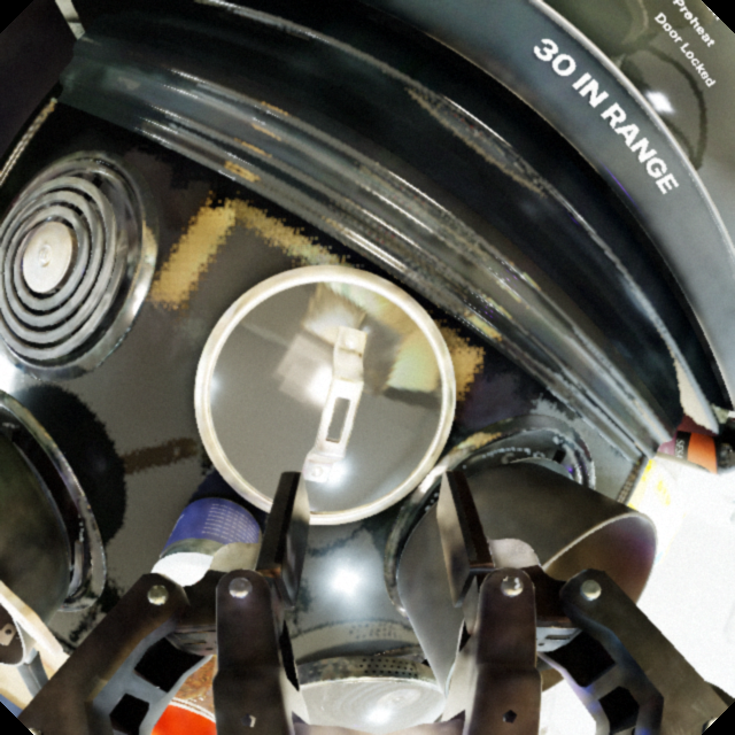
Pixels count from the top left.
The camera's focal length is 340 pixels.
Prompt: How far off is the spot at pixel [201, 200] from whoever took this picture? In centimetres, please.
Response: Around 19.7 cm.

Prompt: Is the spot at pixel [79, 386] nearer the camera than the spot at pixel [399, 57], or is it the reverse?
Response: The spot at pixel [399, 57] is nearer.

Prompt: Pick the farther one: the spot at pixel [255, 106] or the spot at pixel [474, 552].
Response: That would be the spot at pixel [255, 106].

Prompt: Estimate how far from the lens the spot at pixel [447, 90] is. In centimetres, please.
Response: Maybe 13.1 cm.

Prompt: From this vantage point, how far off is the spot at pixel [407, 78]? In centimetres, please.
Response: Around 12.9 cm.

